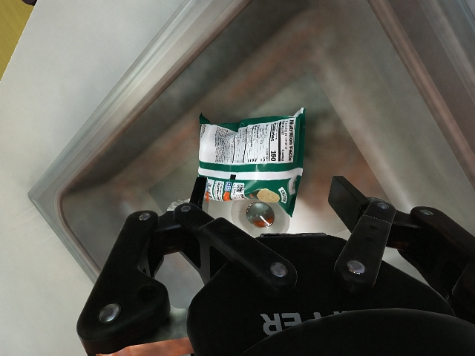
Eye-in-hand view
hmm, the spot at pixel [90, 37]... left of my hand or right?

left

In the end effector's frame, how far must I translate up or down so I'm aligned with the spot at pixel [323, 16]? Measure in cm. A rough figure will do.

up by 12

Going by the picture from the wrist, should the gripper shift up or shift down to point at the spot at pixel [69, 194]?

down

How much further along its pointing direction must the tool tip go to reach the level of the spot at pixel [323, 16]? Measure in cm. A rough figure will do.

11

